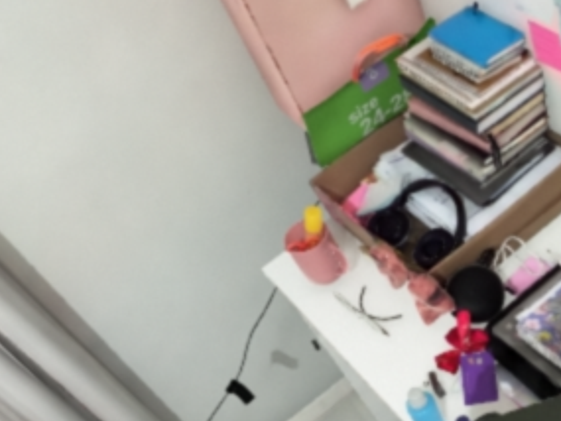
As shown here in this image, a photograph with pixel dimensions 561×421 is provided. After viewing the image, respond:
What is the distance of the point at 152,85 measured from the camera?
1645 millimetres

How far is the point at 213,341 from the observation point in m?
1.991

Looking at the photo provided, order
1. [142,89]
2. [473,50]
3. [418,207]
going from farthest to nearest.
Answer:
[142,89], [418,207], [473,50]

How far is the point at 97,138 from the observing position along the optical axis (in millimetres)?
1643

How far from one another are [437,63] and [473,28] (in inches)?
3.18

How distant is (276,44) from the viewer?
1.542 metres

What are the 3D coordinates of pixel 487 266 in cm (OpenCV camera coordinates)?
(33.4, 8.9, 139.1)

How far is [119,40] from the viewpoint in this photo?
1580 millimetres

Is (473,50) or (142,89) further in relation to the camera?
(142,89)

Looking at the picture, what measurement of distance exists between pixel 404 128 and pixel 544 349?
1.780 ft

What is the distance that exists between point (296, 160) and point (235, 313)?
37.8 cm

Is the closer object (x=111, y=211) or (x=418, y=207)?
(x=418, y=207)

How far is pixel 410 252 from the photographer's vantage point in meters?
1.524

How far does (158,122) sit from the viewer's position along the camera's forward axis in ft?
5.524

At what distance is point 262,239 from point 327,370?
1.580ft

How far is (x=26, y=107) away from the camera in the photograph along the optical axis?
1561mm

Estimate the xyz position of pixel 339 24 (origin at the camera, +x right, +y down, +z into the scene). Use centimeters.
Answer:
(10.8, -32.5, 158.0)
